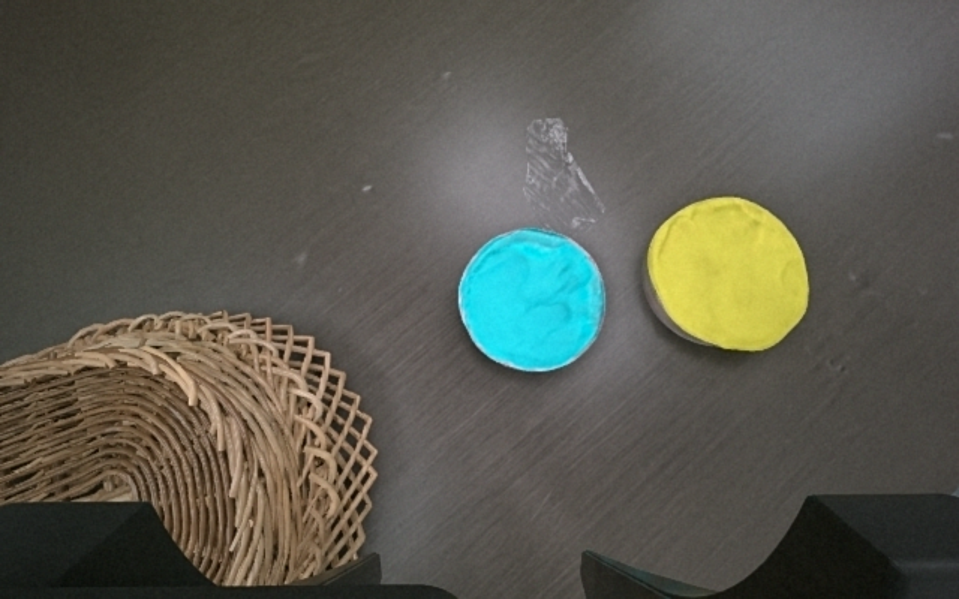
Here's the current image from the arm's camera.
three-part gripper move to the tan wicker basket @ (191, 394): Left 5.2 inches / up 1.6 inches / forward 1.9 inches.
the round yellow container @ (709, 250) fingertip range: 8.1 inches.
the round blue container @ (528, 277) or the point at (642, 298) nearest fingertips: The round blue container @ (528, 277).
the point at (448, 271) left/right from fingers: Left 0.8 inches.
gripper lateral delta to the point at (866, 288): Right 9.5 inches.
the point at (866, 288) depth (from camera): 9.2 inches.
